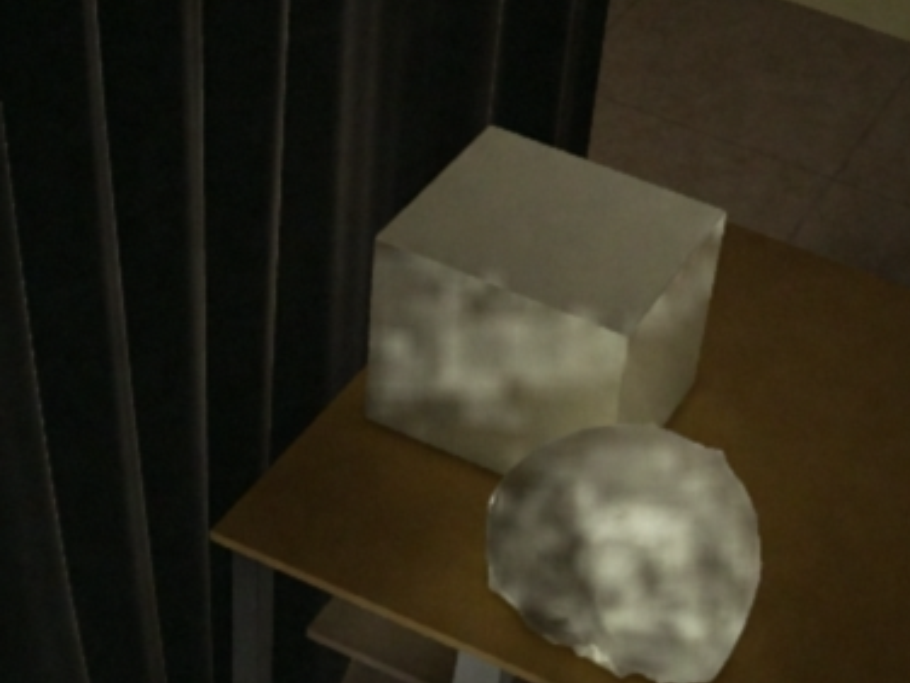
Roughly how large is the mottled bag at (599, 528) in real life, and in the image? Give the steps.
Actual span ≈ 25.5 cm
Opposite edges: (501, 479), (752, 605)
Span in the image = sqrt((752 - 501)^2 + (605 - 479)^2) = 281 px
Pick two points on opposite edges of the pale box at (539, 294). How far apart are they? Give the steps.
Actual span ≈ 32.9 cm
Opposite edges: (478, 464), (589, 160)
Span in the image = sqrt((589 - 478)^2 + (464 - 160)^2) = 324 px
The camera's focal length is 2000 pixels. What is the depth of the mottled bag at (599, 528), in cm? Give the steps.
Depth = focal length * actual span / span in the image = 2000 * 25.5 / 281 = 181.5 cm
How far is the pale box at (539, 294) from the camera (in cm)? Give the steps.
Depth = focal length * actual span / span in the image = 2000 * 32.9 / 324 = 203.1 cm
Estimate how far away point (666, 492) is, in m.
1.719
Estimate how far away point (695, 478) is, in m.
1.721
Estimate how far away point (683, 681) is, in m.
1.818
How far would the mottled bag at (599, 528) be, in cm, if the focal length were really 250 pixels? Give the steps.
Depth = focal length * actual span / span in the image = 250 * 25.5 / 281 = 22.7 cm
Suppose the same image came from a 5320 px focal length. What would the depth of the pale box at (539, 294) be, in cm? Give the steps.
Depth = focal length * actual span / span in the image = 5320 * 32.9 / 324 = 540.2 cm
